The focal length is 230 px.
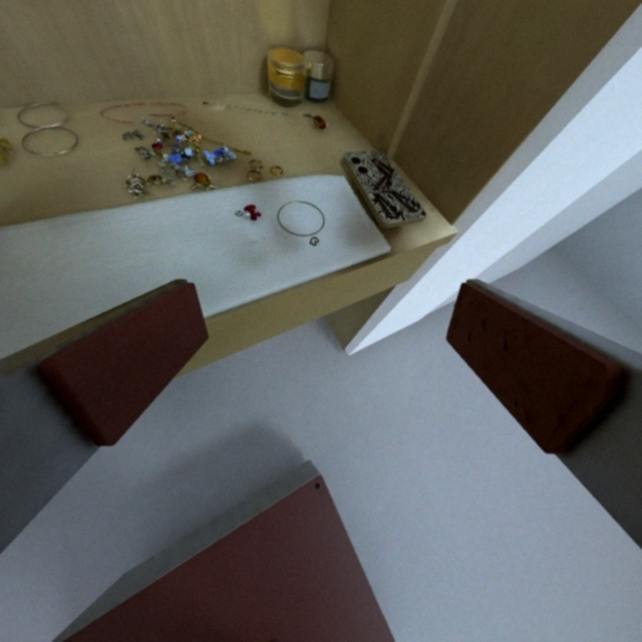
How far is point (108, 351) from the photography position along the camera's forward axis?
4.5 cm

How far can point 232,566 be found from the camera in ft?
1.56

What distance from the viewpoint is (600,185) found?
0.54m

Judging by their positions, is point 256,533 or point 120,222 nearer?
point 120,222

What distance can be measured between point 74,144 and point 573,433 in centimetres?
53.2

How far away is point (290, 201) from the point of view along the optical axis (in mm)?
313

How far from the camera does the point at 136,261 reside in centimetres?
24.3

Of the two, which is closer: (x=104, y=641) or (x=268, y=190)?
(x=268, y=190)

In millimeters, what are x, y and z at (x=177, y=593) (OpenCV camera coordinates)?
(-283, 536, 450)

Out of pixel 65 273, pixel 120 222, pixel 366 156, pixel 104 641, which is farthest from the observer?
pixel 104 641

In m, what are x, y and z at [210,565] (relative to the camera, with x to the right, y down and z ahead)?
(-0.229, 0.505, 0.473)

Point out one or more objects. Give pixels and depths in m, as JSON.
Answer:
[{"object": "phone", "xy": [368, 177], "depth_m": 0.364}, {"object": "yellow jar", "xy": [293, 92], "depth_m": 0.410}]

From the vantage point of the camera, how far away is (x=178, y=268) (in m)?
0.25

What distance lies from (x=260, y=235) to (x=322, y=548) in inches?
25.91

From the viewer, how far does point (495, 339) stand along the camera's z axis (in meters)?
0.06

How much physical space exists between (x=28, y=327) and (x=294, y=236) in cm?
26.6

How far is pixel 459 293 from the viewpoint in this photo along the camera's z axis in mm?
72

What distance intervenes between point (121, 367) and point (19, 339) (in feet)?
0.86
